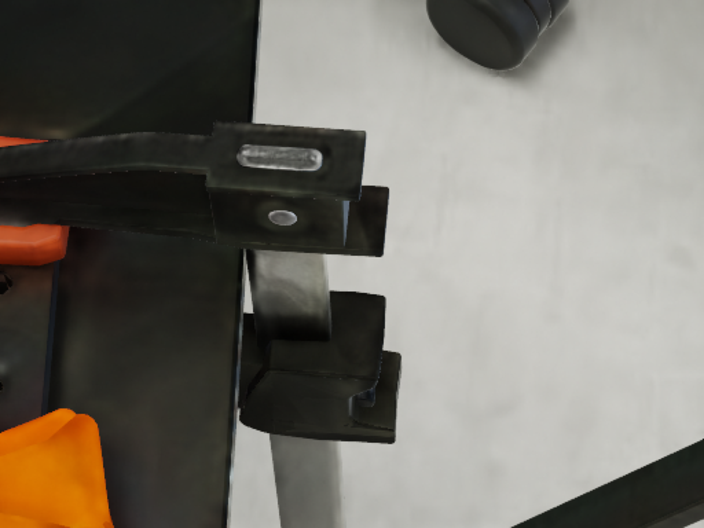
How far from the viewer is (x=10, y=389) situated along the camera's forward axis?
59.3 centimetres

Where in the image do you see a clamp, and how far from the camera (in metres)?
(293, 332), 0.648 metres

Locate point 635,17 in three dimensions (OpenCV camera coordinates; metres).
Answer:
(0.158, -0.137, 1.524)

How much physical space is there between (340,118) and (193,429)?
0.895m

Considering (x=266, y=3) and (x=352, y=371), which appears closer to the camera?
(x=352, y=371)

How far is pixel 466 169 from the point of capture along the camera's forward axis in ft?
4.839

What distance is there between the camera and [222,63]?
646 mm

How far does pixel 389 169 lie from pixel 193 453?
882 mm

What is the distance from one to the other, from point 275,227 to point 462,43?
0.913m

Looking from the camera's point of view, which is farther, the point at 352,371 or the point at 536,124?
the point at 536,124

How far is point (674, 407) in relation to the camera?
1412mm

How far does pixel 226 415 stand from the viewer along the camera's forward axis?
0.603m

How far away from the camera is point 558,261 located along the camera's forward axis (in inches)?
57.06

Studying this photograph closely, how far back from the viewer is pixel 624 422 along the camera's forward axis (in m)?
1.408

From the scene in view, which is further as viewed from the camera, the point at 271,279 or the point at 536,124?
the point at 536,124

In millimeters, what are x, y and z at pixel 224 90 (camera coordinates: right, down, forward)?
(-30, -41, 642)

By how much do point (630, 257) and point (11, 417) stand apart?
0.890 meters

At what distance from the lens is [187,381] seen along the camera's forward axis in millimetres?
607
